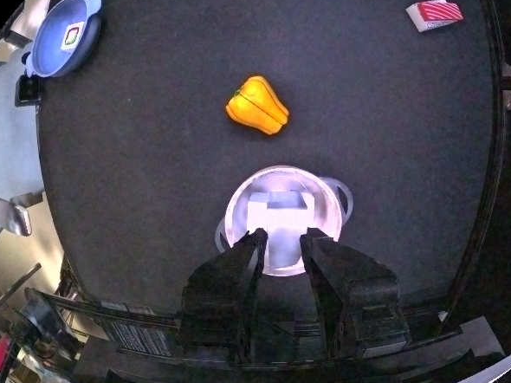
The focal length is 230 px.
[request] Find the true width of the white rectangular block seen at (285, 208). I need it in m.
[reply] 0.022
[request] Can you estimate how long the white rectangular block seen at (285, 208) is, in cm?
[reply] 4.7
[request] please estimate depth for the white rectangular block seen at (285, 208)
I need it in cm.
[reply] 12.1
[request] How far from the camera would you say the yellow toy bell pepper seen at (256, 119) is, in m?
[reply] 0.202
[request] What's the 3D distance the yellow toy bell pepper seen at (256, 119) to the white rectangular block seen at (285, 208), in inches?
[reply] 4.9
